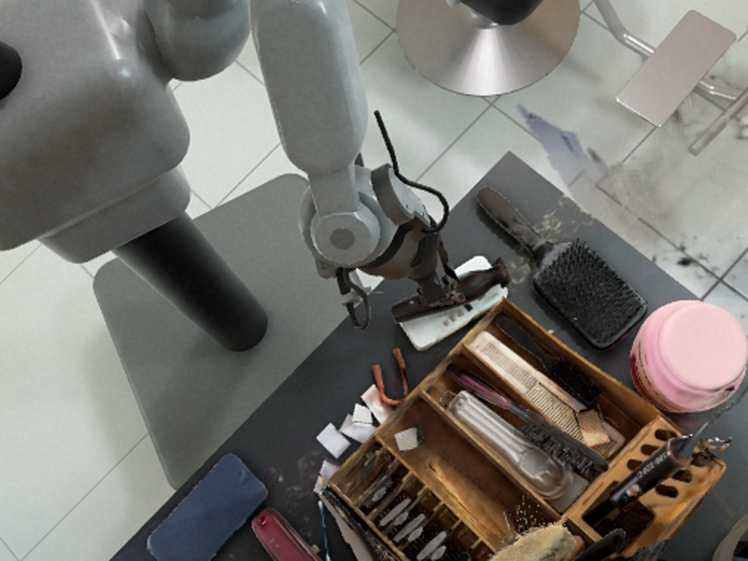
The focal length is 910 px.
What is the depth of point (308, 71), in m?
0.750
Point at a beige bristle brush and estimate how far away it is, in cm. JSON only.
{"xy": [524, 554], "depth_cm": 90.3}
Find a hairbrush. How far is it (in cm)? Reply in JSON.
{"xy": [468, 382], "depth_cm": 112.9}
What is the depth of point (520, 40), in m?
2.350
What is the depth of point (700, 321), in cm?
98.1
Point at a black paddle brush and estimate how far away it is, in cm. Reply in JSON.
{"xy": [574, 281], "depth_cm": 115.2}
